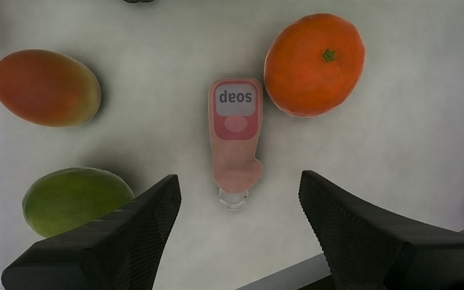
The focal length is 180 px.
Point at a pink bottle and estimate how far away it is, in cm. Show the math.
Pixel: (237, 140)
Opposite edges: (235, 78), (235, 192)
Apparent span = 192 − 78 = 114 px
Physical span ≈ 9.7 cm
Depth = focal length × physical span ÷ apparent span = 180 × 9.7 ÷ 114 = 15.3 cm
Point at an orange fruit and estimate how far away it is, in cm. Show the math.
Pixel: (318, 45)
Opposite edges: (271, 43), (355, 85)
Apparent span = √((355 − 271)² + (85 − 43)²) = 94 px
Physical span ≈ 6.6 cm
Depth = focal length × physical span ÷ apparent span = 180 × 6.6 ÷ 94 = 12.6 cm
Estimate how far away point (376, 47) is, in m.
0.17
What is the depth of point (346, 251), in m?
0.07
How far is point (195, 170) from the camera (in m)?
0.19
